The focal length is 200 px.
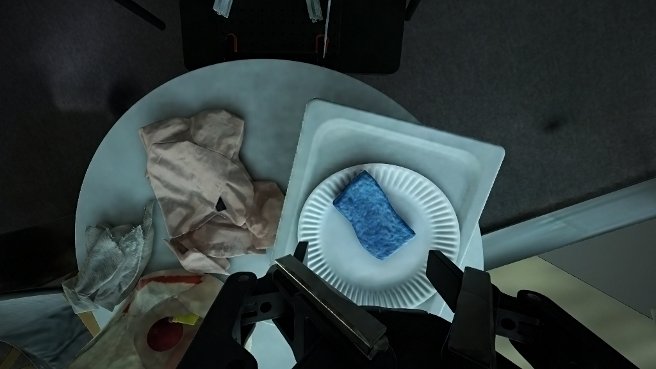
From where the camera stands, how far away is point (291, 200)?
0.950 feet

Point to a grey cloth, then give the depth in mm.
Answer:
(109, 286), 469 mm

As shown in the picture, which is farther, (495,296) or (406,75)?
(406,75)

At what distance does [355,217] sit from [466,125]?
45.64 inches

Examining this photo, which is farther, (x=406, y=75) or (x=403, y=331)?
(x=406, y=75)

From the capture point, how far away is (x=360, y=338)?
0.06 meters

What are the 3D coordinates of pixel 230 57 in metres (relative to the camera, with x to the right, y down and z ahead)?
(-0.238, -0.312, 0.500)

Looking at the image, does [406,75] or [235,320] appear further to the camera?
[406,75]

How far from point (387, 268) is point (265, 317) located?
243 mm

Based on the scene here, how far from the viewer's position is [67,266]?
1072mm

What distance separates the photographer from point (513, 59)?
1.04m

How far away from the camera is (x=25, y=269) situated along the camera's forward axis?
2.996 ft

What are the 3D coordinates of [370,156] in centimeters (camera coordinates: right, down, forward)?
(5.8, -3.8, 27.7)

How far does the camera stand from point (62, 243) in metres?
1.05

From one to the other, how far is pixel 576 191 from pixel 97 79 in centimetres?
279.7

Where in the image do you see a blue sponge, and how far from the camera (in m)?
(370,200), 0.268 m

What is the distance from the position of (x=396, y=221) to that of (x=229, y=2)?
63.2cm

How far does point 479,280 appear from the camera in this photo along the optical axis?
0.09 meters

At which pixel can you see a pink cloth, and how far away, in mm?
(197, 199), 445 mm

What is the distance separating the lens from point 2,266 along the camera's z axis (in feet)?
2.80
